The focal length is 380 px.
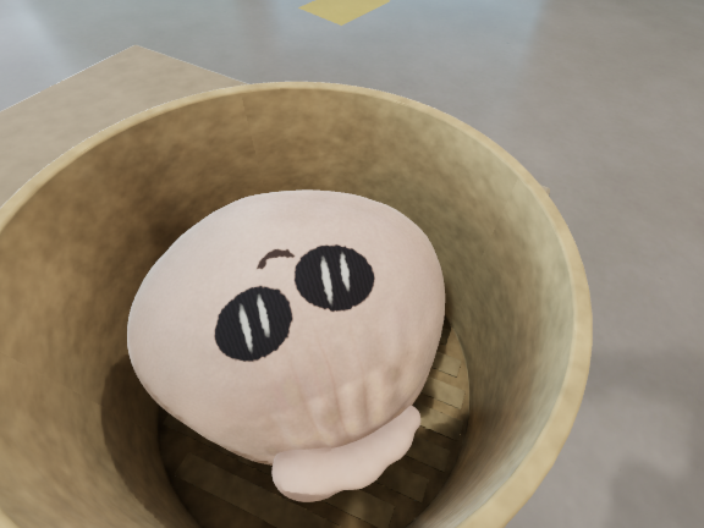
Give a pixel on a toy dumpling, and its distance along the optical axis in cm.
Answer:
(253,286), 8.8 cm

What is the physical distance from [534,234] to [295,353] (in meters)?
0.069

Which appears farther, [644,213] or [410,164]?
[644,213]

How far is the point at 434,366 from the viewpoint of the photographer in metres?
0.158

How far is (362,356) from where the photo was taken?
0.088 m

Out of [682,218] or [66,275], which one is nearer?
[66,275]

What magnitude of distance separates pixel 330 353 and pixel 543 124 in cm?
173.7

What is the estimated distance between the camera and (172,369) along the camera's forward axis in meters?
0.092

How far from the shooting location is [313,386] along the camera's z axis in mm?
86

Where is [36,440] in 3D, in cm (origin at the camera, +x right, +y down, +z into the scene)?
(-6.2, 3.5, 8.1)

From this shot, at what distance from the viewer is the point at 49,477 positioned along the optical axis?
76mm

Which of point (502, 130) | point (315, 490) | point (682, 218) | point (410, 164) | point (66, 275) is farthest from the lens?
point (502, 130)

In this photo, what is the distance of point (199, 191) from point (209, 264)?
57mm

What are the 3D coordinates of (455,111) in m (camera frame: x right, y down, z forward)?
(0.434, -0.633, 1.545)

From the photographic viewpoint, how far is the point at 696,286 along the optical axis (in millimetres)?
1037

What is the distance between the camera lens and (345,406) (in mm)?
89

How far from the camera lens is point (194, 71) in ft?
1.007

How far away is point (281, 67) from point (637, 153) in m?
1.532
